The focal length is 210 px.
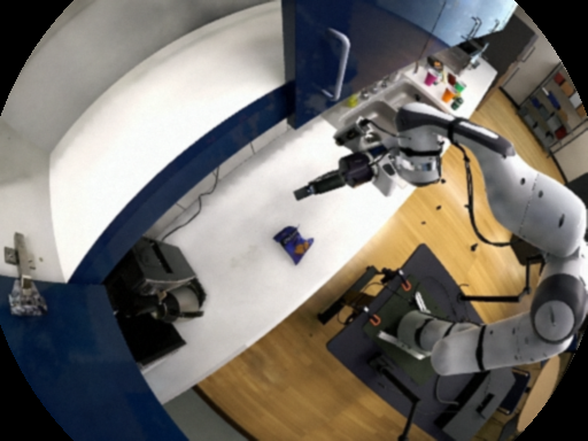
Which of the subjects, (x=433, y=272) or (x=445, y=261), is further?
(x=445, y=261)

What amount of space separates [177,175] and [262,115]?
0.139 m

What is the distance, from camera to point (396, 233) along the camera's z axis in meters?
1.719

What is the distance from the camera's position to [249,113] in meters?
0.248

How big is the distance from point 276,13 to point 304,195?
1.426 feet

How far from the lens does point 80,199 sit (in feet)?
0.672

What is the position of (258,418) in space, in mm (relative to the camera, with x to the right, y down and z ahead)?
(-306, 1729, 1291)

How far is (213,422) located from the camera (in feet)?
3.603

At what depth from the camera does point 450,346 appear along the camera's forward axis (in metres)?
0.334

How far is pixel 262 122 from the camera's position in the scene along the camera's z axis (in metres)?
0.283

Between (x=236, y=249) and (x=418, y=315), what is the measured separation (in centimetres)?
75.0

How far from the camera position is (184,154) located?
222 mm

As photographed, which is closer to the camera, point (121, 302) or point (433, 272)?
point (121, 302)

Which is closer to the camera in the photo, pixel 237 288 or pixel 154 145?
pixel 154 145

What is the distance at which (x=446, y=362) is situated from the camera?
320 millimetres

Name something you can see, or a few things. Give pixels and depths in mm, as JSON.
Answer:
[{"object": "blue snack bag", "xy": [291, 244], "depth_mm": 781}, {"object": "blue cupboard door", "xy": [436, 30], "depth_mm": 291}, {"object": "steel coffee carafe", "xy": [183, 298], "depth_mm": 676}]

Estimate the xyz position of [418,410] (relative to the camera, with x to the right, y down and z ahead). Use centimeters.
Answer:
(57.5, 87.6, 59.0)

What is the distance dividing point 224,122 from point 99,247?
9.22 inches
